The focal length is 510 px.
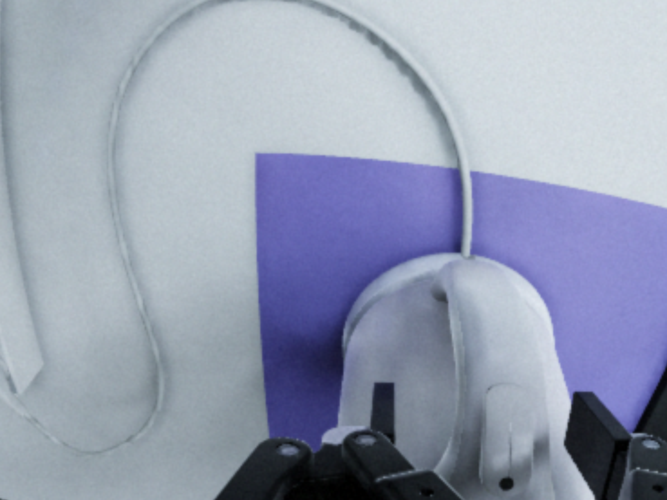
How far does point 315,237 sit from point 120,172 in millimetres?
130

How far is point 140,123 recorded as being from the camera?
0.283 metres

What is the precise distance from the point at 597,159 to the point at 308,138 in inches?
6.34

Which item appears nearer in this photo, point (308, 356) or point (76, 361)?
point (308, 356)

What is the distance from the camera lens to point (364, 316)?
11.36 inches

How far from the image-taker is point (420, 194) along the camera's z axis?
0.281 m

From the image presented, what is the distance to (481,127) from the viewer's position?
0.852 ft

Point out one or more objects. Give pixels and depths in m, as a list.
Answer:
- white power cord [380, 37]: 0.240 m

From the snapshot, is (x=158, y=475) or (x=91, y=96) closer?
(x=91, y=96)

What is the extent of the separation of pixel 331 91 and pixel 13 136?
215mm

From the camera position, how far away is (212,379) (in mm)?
365

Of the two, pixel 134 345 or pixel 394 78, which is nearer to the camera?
pixel 394 78

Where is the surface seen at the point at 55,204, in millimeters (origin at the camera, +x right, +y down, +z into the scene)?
(-190, -39, 313)

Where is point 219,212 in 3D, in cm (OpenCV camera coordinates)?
(-6.9, -2.4, 30.3)

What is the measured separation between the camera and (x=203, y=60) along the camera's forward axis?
263 mm

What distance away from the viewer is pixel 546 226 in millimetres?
277

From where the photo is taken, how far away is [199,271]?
0.323m

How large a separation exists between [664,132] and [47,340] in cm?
46.1
